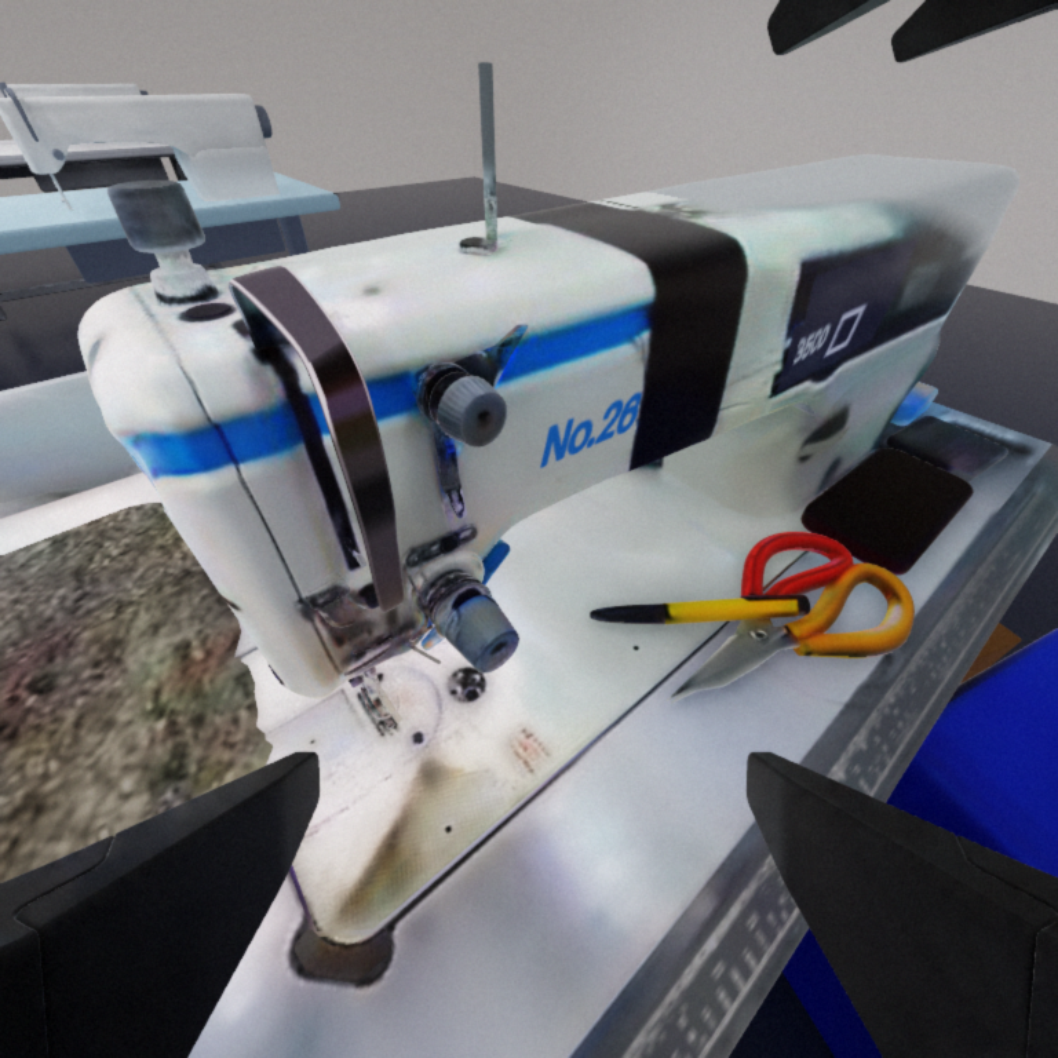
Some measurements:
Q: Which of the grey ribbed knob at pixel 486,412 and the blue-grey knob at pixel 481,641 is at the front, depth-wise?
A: the grey ribbed knob
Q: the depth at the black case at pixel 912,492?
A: about 41.1 cm
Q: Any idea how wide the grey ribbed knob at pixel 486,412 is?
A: about 1.8 cm
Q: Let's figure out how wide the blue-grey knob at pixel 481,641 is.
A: about 2.6 cm
